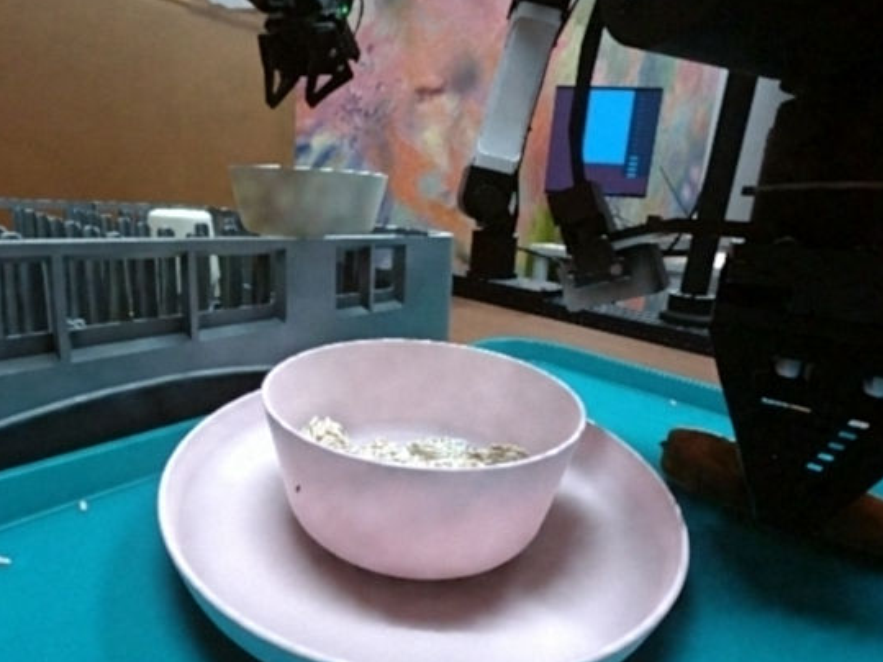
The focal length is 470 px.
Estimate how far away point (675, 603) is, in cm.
15.0
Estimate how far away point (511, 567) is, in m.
0.16
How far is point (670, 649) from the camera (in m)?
0.13
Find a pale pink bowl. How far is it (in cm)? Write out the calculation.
Location: (344, 507)
Opposite edges: (276, 458), (571, 458)
Apparent span = 571 - 276 = 295 px
True span ≈ 9.1 cm
Distance = focal length · true span / apparent span = 470 · 9.1 / 295 = 14.5 cm
